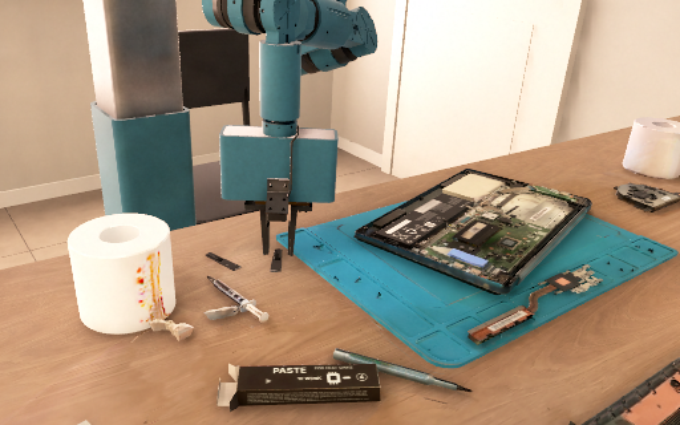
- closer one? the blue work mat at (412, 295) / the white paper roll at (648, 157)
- the blue work mat
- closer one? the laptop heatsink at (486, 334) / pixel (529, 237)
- the laptop heatsink at (486, 334)
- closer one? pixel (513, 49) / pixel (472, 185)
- pixel (472, 185)
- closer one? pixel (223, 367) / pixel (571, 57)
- pixel (223, 367)
